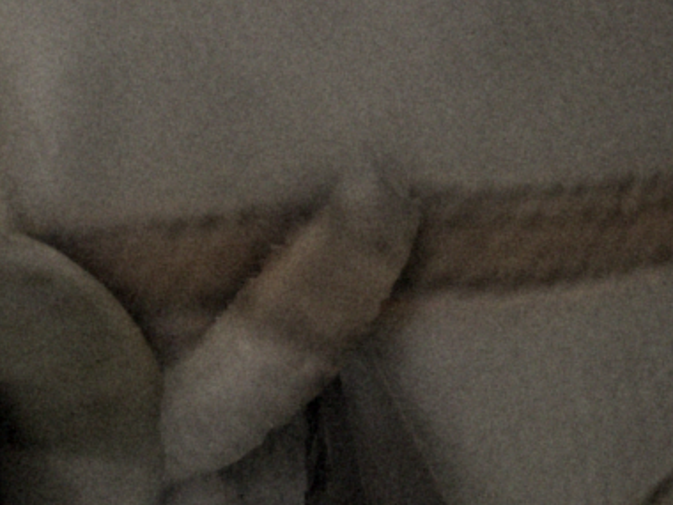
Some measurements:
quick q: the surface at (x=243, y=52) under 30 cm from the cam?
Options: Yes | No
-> Yes
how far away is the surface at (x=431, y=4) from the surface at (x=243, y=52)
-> 1.7 cm
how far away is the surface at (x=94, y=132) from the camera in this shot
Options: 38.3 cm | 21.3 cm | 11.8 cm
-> 11.8 cm
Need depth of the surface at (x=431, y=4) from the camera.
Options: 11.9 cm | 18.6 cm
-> 11.9 cm
